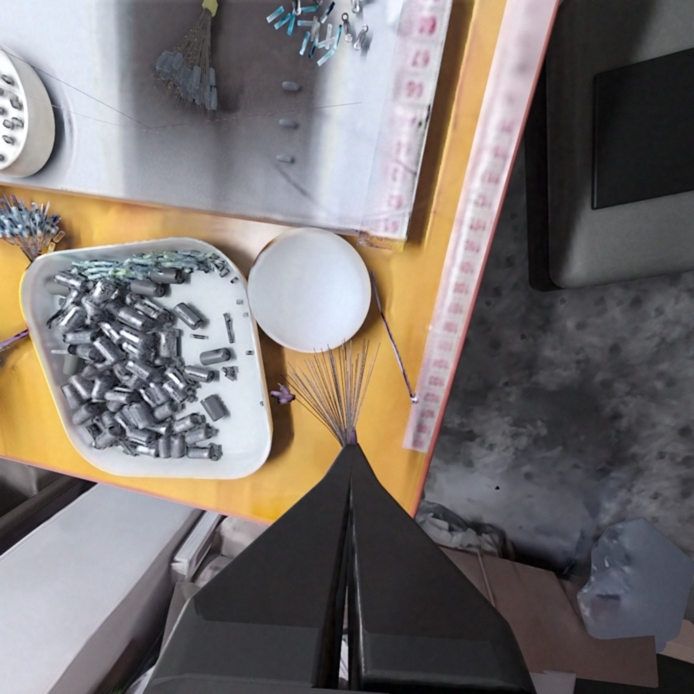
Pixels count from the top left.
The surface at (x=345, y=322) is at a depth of 13 cm.
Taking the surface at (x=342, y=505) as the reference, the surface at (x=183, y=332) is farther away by 11 cm.
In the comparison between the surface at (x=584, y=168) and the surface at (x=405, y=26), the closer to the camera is the surface at (x=405, y=26).
